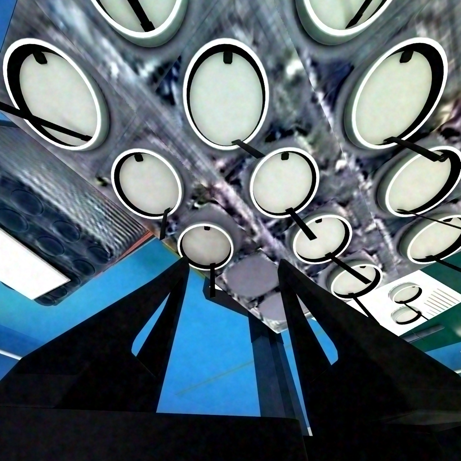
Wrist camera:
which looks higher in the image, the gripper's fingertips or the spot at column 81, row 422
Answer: The gripper's fingertips
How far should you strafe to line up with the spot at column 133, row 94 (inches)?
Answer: 2.3 in left
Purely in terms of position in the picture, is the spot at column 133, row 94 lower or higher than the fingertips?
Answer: Higher
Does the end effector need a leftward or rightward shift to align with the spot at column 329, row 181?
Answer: Right
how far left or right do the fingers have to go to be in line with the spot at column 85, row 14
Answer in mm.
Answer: 75 mm left
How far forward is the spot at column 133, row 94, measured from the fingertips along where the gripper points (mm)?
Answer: 35 mm
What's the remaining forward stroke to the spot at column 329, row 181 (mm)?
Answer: 34 mm
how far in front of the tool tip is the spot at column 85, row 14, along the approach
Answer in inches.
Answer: 1.6 in
